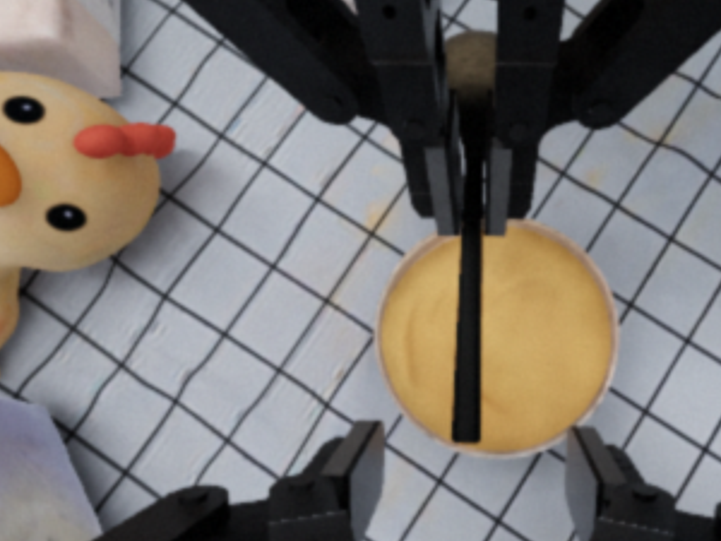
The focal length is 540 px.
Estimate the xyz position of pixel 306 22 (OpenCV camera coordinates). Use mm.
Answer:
(-8, -56, 139)

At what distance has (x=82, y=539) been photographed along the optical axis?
0.301m

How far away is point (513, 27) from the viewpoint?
3.96 inches

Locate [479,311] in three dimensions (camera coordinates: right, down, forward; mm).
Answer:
(38, 12, 157)

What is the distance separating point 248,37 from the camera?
0.122m

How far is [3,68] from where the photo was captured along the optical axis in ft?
1.182

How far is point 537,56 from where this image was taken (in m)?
0.104

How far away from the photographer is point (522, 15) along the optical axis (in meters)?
0.098

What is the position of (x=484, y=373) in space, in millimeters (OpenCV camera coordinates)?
(66, 52, 261)

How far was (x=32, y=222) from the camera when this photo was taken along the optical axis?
0.942ft

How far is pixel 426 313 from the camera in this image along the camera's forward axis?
26.7 centimetres

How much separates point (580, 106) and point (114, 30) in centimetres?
34.5

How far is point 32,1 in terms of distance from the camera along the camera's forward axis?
340mm
